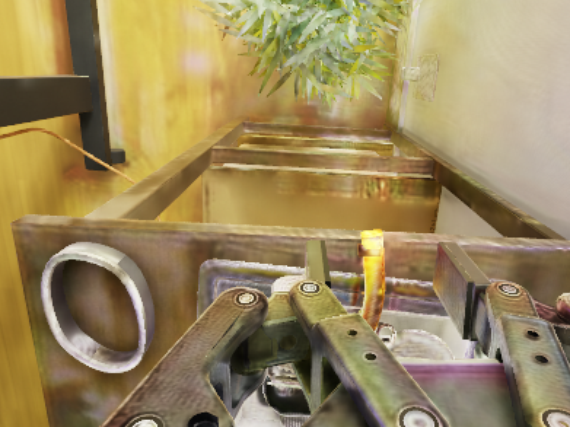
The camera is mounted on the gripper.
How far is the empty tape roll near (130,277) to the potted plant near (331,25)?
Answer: Somewhere around 411 millimeters.
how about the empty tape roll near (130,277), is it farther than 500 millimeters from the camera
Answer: No
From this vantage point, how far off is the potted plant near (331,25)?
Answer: It's roughly 513 millimeters from the lens.
